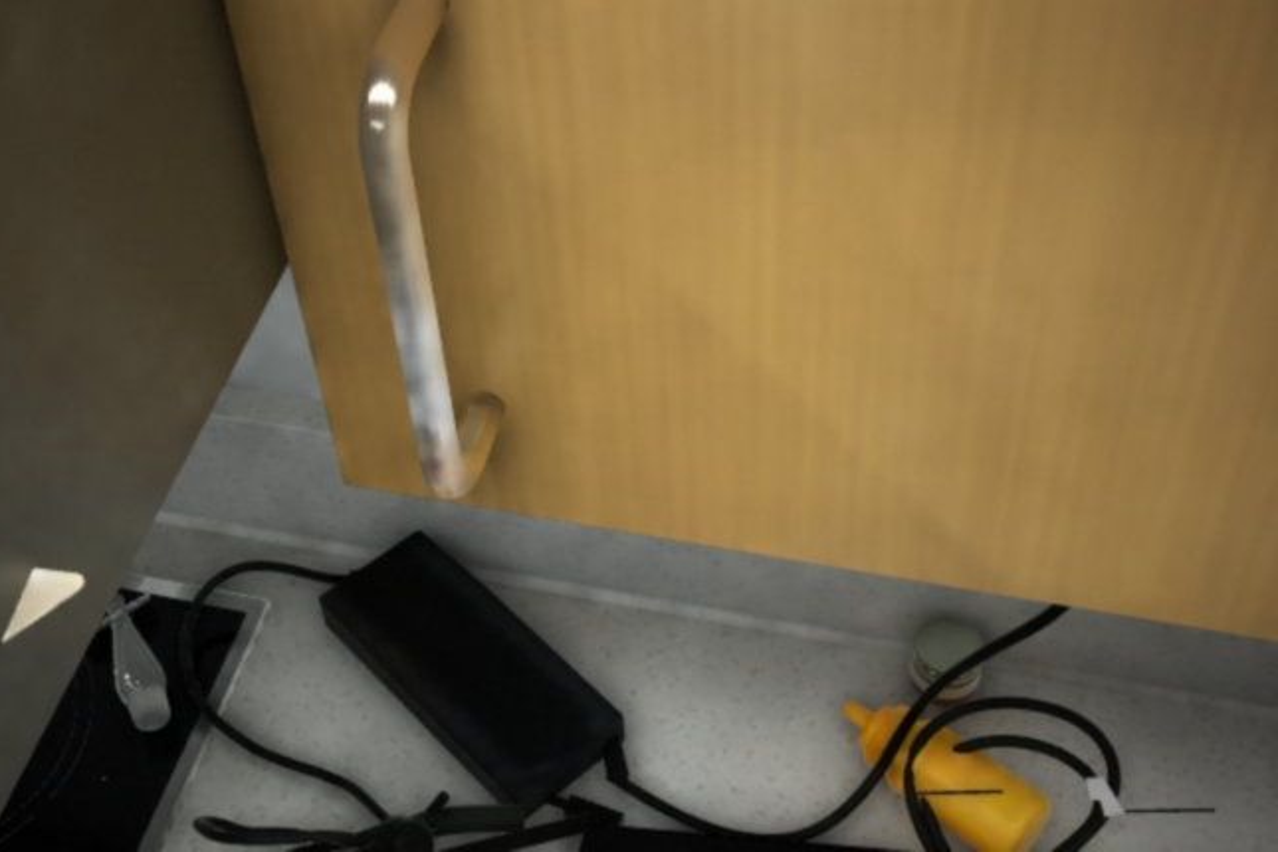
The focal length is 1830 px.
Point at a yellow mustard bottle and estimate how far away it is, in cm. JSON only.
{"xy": [1019, 801], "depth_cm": 85.6}
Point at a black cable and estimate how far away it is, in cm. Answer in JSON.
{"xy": [230, 734], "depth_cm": 95.4}
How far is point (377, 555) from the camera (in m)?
1.037
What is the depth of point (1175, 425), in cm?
33.3
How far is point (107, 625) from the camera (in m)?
1.017
